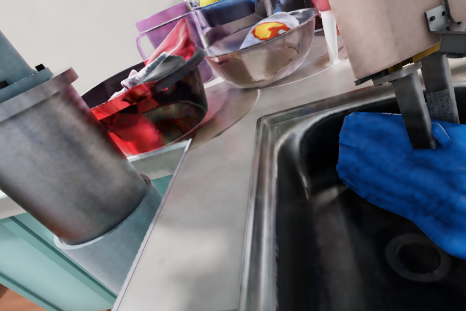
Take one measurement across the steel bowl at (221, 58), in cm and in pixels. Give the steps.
Actual size: about 23.6 cm
Edges: (215, 72), (314, 32)
Size in the image = sqrt((314 - 215)^2 + (72 - 32)^2) = 107 px
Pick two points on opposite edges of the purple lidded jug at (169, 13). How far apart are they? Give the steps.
Actual size: about 15.5 cm
Edges: (136, 28), (190, 5)
Size in the image = sqrt((190 - 136)^2 + (28 - 5)^2) = 59 px
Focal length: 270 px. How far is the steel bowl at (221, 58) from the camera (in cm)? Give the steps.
Depth = focal length * actual size / size in the image = 270 * 23.6 / 107 = 59.6 cm
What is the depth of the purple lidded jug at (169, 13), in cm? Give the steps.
Depth = focal length * actual size / size in the image = 270 * 15.5 / 59 = 70.9 cm
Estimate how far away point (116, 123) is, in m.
0.491
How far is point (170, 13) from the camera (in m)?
0.675
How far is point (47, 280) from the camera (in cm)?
96.4
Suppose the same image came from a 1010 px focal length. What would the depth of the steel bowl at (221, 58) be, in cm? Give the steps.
Depth = focal length * actual size / size in the image = 1010 * 23.6 / 107 = 222.8 cm
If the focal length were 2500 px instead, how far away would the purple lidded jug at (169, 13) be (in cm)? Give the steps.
Depth = focal length * actual size / size in the image = 2500 * 15.5 / 59 = 656.8 cm
